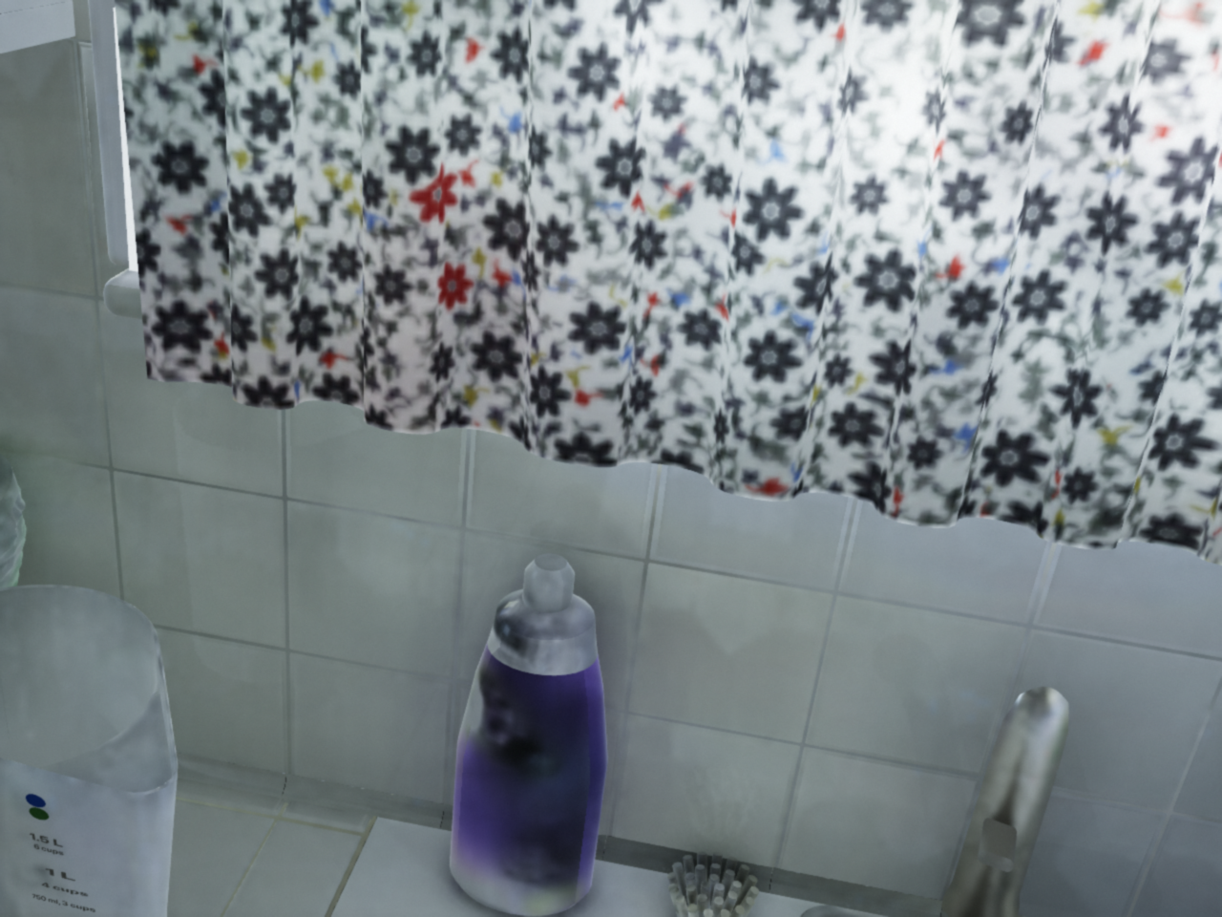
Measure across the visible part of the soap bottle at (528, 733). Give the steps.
Physical size: about 8.6 cm
Edges: (461, 725), (607, 743)
Apparent size = sqrt((607 - 461)^2 + (743 - 725)^2) = 147 px
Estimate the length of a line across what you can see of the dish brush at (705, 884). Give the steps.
Physical size: about 5.4 cm
Edges: (669, 884), (755, 884)
Apparent size = 755 - 669 = 86 px
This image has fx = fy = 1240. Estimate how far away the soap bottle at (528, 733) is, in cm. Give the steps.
Distance = focal length * physical size / apparent size = 1240 * 8.6 / 147 = 72.5 cm
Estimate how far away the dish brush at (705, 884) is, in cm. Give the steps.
Distance = focal length * physical size / apparent size = 1240 * 5.4 / 86 = 77.9 cm
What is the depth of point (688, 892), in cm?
76.3
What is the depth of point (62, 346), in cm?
72.8
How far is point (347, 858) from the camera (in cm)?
80.0
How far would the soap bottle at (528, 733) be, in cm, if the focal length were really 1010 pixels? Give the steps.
Distance = focal length * physical size / apparent size = 1010 * 8.6 / 147 = 59.1 cm
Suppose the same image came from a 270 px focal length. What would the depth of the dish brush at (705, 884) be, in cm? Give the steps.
Distance = focal length * physical size / apparent size = 270 * 5.4 / 86 = 17.0 cm
